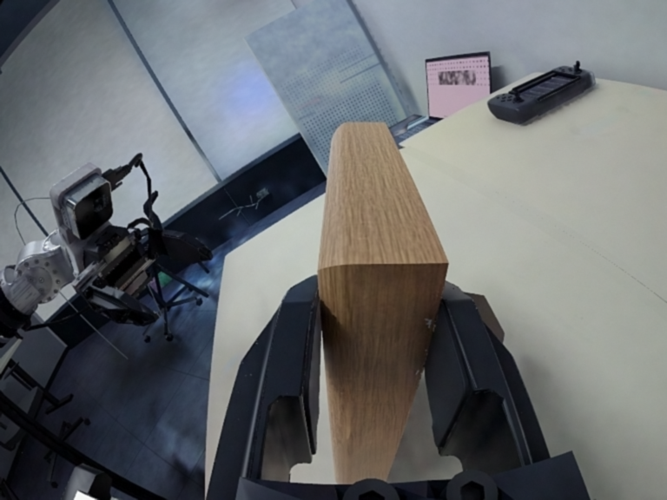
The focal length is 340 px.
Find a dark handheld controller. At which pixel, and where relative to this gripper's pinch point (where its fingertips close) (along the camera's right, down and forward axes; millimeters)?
(528, 99), offset (307, -256, 348)

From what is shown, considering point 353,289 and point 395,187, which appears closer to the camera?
point 353,289

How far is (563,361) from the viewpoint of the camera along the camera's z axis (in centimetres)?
18.7

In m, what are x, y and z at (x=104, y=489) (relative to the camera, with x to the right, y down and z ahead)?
(-0.034, 0.036, 0.034)

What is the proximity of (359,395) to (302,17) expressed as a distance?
168.6cm

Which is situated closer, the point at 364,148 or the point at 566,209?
the point at 364,148

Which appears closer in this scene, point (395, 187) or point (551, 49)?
point (395, 187)

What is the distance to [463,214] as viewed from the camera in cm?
37.1

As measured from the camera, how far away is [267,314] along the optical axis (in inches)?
16.23

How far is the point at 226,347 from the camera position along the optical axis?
39.9 centimetres

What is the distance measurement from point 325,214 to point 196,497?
4.930 ft

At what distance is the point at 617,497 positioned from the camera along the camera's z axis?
3.99 inches

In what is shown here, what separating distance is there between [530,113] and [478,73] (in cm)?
44.4

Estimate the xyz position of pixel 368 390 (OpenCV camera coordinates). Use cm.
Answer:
(1.0, 4.1, 9.4)

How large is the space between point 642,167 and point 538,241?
175mm

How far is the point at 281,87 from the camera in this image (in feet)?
4.848

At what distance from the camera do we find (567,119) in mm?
411

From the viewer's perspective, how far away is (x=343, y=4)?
4.370 feet
